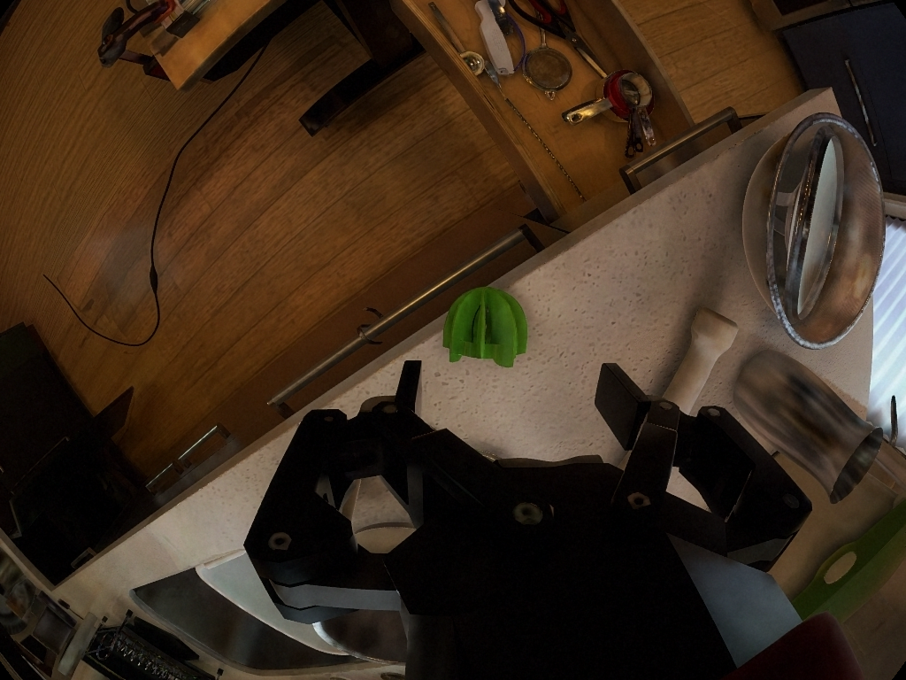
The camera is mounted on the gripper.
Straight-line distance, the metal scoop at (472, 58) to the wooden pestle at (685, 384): 51.2 centimeters.
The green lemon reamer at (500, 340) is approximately 5.8 centimeters in width.
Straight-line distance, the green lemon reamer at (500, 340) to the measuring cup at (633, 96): 48.9 centimeters.
